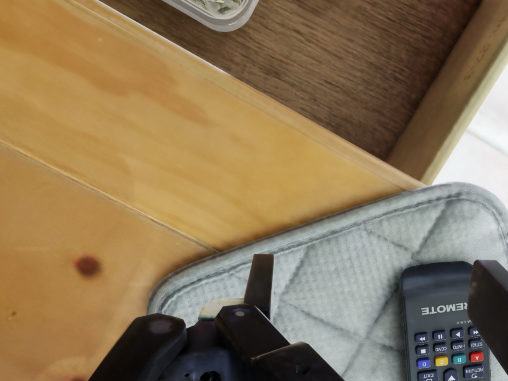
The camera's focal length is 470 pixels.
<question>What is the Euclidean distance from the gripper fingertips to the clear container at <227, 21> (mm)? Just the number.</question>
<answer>305</answer>
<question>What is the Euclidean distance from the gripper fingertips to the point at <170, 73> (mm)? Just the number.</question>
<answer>146</answer>
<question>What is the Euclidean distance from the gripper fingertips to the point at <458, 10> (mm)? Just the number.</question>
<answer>403</answer>
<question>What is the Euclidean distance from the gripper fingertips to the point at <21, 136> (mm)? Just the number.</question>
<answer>195</answer>
